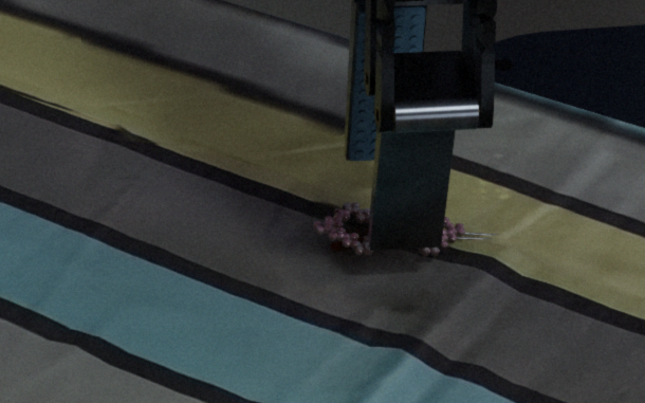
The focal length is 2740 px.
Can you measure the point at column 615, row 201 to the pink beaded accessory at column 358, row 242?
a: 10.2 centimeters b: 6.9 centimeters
a
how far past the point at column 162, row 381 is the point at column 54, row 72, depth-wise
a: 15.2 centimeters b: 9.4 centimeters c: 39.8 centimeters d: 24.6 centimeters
a
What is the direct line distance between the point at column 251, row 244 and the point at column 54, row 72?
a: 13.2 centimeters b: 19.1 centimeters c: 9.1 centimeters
a
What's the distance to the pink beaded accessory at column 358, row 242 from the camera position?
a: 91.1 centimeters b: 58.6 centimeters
a
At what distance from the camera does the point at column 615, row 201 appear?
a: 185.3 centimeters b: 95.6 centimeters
b
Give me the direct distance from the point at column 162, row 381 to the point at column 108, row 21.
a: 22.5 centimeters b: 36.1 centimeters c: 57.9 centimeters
a
